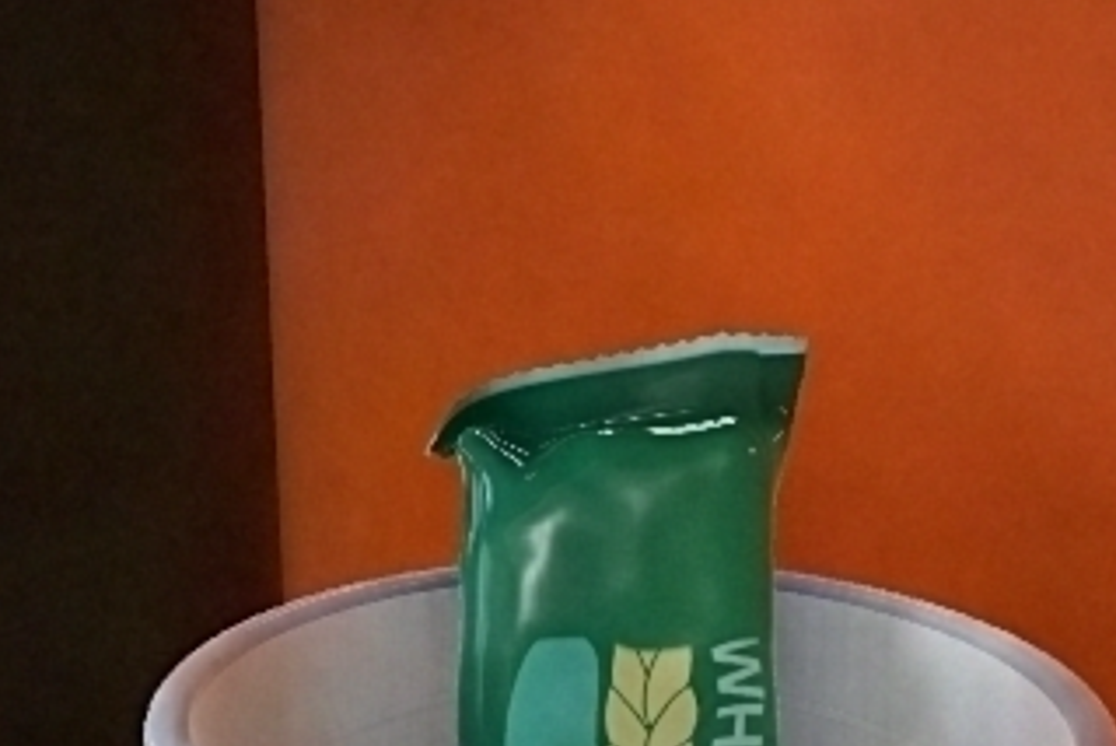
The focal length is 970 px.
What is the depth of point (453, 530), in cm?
33.7
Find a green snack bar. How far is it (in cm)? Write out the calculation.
Location: (613, 702)
Edge pixels: (461, 600), (772, 612)
Size in the image = sqrt((772 - 461)^2 + (612 - 600)^2) = 311 px
True size ≈ 3.8 cm
Distance from the camera = focal length * true size / size in the image = 970 * 3.8 / 311 = 11.9 cm
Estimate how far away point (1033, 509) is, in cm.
17.0
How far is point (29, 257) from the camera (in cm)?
39.9
